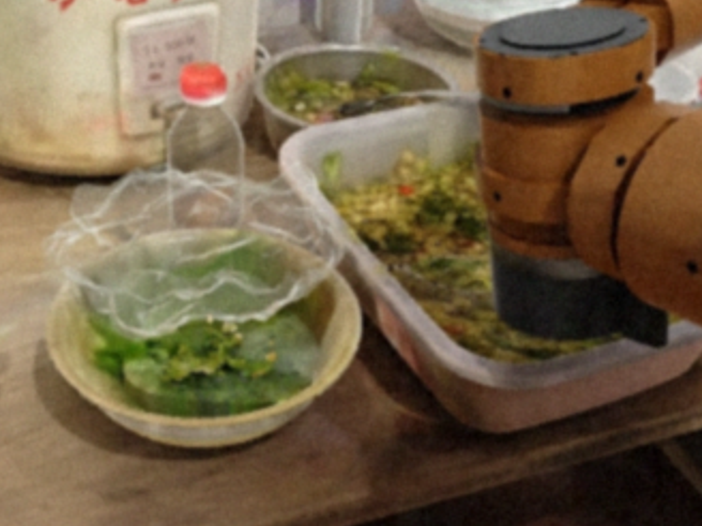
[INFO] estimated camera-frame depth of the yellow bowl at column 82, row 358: 22 in.
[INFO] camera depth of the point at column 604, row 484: 55 in.
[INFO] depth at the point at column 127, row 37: 28 in.
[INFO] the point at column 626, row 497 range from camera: 54 in.
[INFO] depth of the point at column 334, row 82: 35 in.
